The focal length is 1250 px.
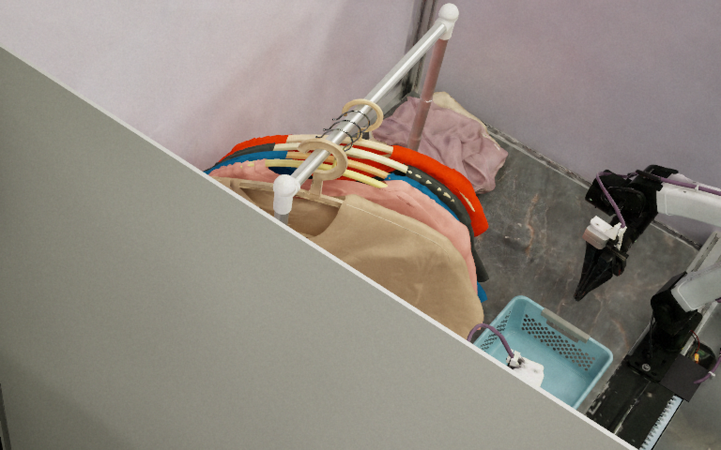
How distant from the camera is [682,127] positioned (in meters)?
2.527

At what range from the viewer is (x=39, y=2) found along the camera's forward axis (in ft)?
5.129

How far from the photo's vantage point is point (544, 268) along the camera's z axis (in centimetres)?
250.2

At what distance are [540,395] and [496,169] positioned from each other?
1530mm

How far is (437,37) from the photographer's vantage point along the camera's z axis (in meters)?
2.060

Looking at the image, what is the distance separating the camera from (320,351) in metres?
1.342

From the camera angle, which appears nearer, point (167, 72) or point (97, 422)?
point (97, 422)

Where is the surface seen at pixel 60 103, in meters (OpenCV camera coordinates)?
(-0.328, -0.133, 1.363)

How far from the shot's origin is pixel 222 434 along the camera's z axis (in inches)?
62.84

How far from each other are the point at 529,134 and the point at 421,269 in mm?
879

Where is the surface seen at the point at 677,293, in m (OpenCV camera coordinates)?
(0.578, 0.126, 2.274)

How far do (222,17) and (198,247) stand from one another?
2.370 ft

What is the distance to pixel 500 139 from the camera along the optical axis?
9.168ft

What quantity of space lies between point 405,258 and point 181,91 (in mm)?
448

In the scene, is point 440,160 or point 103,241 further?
point 440,160

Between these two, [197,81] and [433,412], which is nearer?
[433,412]

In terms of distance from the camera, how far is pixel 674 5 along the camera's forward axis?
7.746ft
